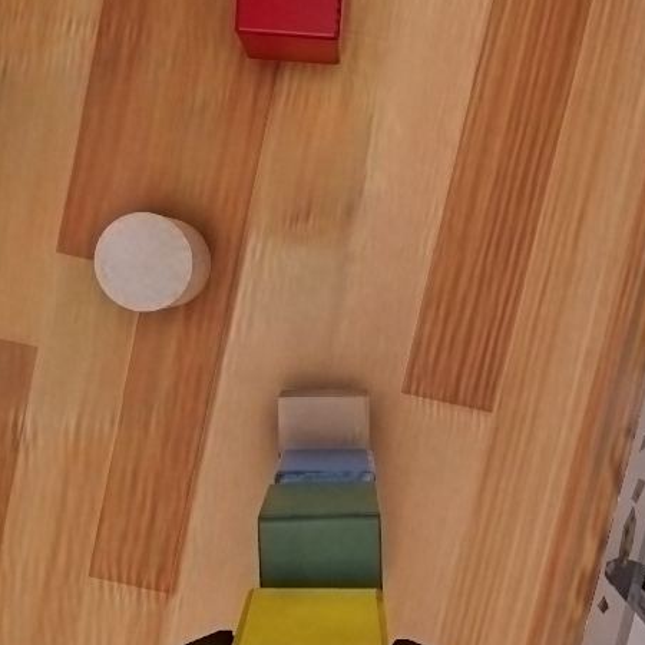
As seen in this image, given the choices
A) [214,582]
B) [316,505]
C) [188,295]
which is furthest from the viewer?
[214,582]

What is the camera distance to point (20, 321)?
0.256 meters

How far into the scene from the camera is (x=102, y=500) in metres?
0.259

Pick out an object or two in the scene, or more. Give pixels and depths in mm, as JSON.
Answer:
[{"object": "natural wood plank", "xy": [333, 429], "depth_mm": 240}, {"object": "cylinder", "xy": [168, 255], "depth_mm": 222}, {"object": "blue block", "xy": [357, 466], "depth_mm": 217}]

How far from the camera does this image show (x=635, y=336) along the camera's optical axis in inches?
9.84

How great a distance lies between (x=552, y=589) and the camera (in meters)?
0.257

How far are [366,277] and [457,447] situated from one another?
2.54 inches

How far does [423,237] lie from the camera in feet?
0.819

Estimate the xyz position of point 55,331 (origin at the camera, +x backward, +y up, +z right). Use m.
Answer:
(-0.256, -0.003, -0.088)

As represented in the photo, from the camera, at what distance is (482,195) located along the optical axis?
24.8 centimetres

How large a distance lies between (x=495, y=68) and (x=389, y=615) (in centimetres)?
18.4

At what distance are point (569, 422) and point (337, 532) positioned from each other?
10.7cm

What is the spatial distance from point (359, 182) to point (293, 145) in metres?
0.024

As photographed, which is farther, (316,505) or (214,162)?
(214,162)

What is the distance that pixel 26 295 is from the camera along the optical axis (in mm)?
255

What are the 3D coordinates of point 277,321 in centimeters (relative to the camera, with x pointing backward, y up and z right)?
(-25.3, 0.0, -1.5)

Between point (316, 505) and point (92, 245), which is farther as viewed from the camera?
point (92, 245)

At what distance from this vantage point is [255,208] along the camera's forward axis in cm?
25.1
